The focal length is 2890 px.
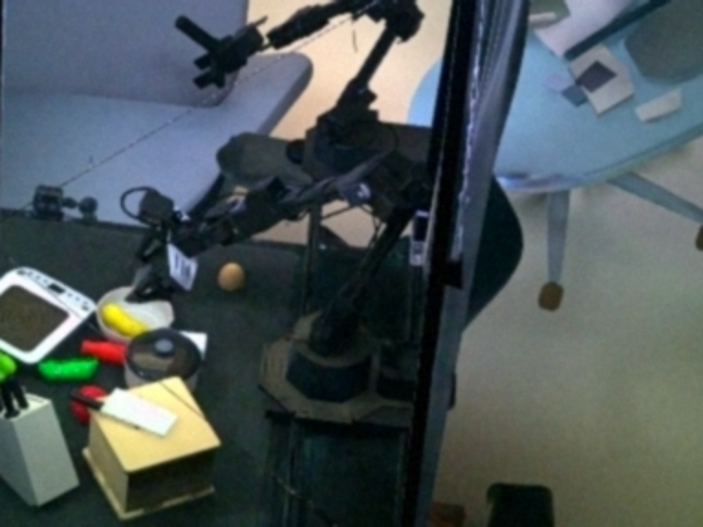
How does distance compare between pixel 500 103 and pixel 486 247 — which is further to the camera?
pixel 486 247

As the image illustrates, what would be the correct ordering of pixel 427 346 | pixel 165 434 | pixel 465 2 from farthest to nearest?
1. pixel 165 434
2. pixel 427 346
3. pixel 465 2

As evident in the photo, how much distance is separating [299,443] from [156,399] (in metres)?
0.24

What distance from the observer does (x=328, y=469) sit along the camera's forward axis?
4.31 m

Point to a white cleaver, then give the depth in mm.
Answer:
(140,408), 4196 mm

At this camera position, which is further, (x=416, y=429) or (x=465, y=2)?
(x=416, y=429)

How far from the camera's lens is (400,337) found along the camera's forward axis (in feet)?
14.33

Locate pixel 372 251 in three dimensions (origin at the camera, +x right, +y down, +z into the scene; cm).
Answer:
(3.0, -1.7, 417.6)

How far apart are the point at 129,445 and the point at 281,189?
44.0cm

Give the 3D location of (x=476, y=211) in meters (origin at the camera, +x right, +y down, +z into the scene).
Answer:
(0.159, -0.066, 3.667)

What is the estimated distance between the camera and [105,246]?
461.2 cm

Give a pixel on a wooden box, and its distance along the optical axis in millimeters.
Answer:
[114, 452], 4139 millimeters

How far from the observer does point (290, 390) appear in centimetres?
437.1

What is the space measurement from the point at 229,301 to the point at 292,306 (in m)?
0.10

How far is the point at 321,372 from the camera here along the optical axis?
432.4 cm

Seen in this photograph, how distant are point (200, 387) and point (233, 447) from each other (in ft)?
0.43

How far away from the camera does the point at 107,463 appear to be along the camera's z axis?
165.44 inches

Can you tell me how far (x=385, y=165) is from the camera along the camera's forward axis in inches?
161.52

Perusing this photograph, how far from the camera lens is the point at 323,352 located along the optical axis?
4321 millimetres

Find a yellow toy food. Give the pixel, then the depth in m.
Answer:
(116,319), 4.445 m
